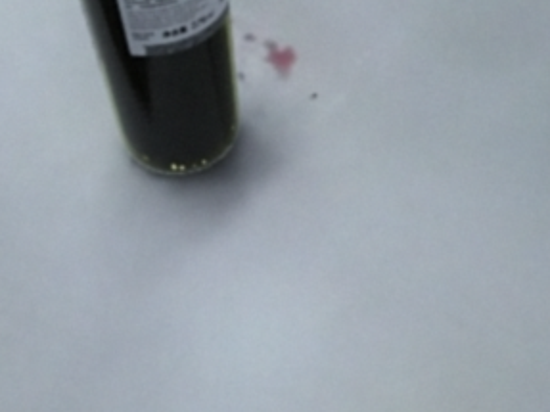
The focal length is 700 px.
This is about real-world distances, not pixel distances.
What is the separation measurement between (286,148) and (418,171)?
6.6 cm

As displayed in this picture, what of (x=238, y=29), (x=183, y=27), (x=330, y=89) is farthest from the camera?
(x=238, y=29)

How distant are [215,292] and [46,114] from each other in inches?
5.61

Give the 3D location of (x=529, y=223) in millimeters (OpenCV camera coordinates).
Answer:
(115, 7, 322)

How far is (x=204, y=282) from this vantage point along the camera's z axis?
1.016 feet

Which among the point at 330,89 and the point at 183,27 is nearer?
the point at 183,27

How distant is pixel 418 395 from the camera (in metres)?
0.279

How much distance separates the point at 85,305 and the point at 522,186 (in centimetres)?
20.5

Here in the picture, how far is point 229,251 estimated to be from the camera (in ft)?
1.043

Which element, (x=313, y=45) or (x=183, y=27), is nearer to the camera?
(x=183, y=27)

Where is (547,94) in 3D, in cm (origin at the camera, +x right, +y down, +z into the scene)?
(14.4, -5.9, 36.7)

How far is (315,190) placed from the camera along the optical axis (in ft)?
1.102

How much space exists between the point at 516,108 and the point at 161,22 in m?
0.198

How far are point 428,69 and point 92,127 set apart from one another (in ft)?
0.601

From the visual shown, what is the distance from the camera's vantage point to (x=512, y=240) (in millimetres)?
317

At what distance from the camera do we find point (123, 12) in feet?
0.842

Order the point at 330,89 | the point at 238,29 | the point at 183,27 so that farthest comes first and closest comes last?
the point at 238,29
the point at 330,89
the point at 183,27

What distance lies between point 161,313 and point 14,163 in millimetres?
116

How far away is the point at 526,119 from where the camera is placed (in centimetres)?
35.8

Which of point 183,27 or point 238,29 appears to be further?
point 238,29

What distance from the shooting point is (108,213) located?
0.332m

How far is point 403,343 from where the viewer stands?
0.956 feet

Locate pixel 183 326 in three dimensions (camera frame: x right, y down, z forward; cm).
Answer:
(-3.8, 4.9, 29.8)
